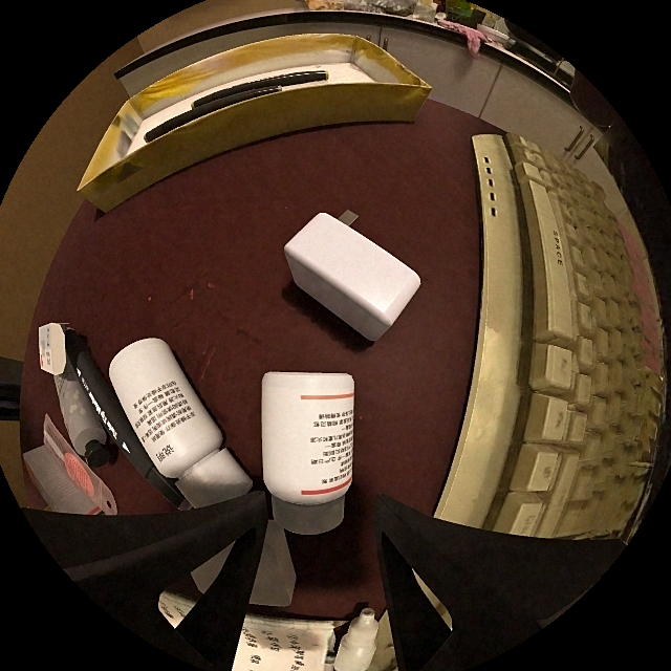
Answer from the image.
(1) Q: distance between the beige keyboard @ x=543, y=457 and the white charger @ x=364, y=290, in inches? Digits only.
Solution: 4
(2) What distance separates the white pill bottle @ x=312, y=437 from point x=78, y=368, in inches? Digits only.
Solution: 6
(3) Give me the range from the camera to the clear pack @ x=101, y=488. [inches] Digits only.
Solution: 3
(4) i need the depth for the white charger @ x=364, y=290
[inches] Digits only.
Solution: 3
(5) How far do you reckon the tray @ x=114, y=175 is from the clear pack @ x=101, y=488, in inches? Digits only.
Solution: 9
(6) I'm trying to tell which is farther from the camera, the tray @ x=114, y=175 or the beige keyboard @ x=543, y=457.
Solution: tray
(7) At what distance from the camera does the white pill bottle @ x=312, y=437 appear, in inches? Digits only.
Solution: 3
